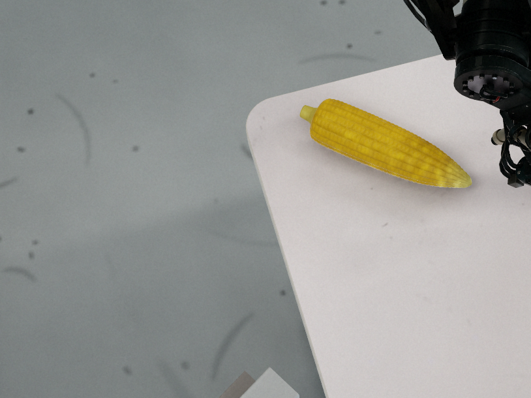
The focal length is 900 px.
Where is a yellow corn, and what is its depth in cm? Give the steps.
Location: (393, 147)
Endpoints: (301, 110), (471, 184)
Apparent size = √((471 − 301)² + (184 − 110)²) = 185 px
Actual size ≈ 19.5 cm
Depth = focal length × actual size / apparent size = 900 × 19.5 / 185 = 94.9 cm
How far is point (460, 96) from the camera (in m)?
1.01
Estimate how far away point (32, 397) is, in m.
1.61
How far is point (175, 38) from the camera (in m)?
1.91
